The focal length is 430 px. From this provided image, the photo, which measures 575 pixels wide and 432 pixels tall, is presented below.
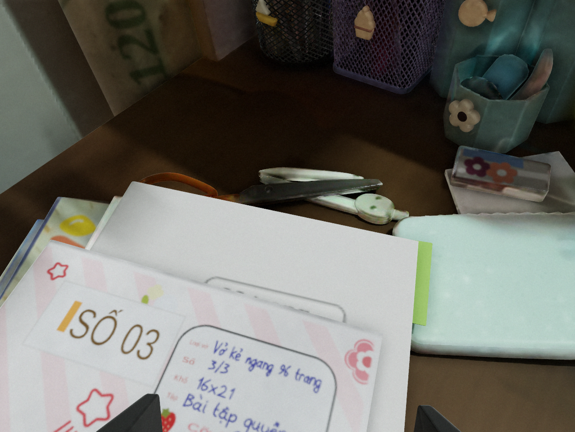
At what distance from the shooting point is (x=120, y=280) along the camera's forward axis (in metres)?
0.194

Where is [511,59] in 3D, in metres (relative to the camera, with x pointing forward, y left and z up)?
(0.287, -0.148, 0.103)

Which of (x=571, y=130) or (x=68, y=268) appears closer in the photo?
(x=68, y=268)

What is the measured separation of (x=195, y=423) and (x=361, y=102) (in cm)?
26.7

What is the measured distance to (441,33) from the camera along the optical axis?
1.046ft

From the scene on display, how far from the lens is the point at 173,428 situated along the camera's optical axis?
15.9 centimetres

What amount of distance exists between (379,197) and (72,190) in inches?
8.42

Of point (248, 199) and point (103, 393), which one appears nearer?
point (103, 393)

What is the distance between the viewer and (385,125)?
32.7cm

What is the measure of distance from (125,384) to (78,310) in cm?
4.0

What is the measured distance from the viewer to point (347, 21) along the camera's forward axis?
14.42 inches

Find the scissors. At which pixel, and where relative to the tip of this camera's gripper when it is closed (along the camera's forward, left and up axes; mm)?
[298, 193], offset (174, -7, 64)

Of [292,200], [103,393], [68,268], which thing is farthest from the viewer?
[292,200]

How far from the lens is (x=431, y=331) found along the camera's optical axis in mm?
207

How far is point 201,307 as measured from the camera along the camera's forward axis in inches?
7.39

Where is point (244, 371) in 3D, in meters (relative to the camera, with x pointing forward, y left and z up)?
(0.172, 0.017, -0.061)

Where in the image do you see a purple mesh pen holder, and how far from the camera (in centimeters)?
(349, 65), 36.1 centimeters

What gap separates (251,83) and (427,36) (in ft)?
0.480

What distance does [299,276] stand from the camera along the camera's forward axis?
20.5 cm

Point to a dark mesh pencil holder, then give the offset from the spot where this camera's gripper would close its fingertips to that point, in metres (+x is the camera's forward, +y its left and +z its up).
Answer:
[266,16], offset (0.251, 0.017, 0.212)
